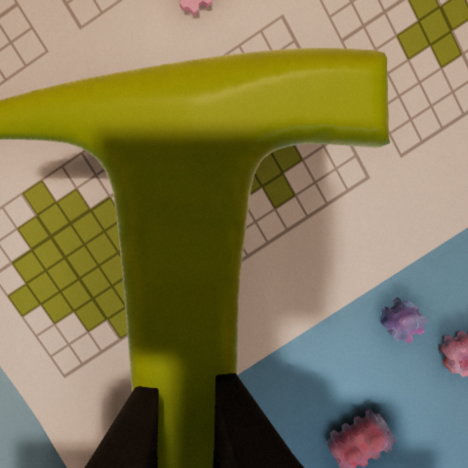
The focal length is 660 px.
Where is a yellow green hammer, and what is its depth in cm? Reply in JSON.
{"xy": [153, 124], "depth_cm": 9.6}
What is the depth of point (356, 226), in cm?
16.7
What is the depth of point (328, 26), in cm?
15.9
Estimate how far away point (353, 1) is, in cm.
15.8
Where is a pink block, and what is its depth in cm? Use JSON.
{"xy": [460, 353], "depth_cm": 17.0}
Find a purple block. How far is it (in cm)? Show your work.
Location: (410, 321)
Edges: (388, 332), (418, 308)
Size in the image = √((418 − 388)² + (332 − 308)²) = 38 px
True size ≈ 1.0 cm
Depth = focal length × true size ÷ size in the image = 660 × 1.0 ÷ 38 = 17.4 cm
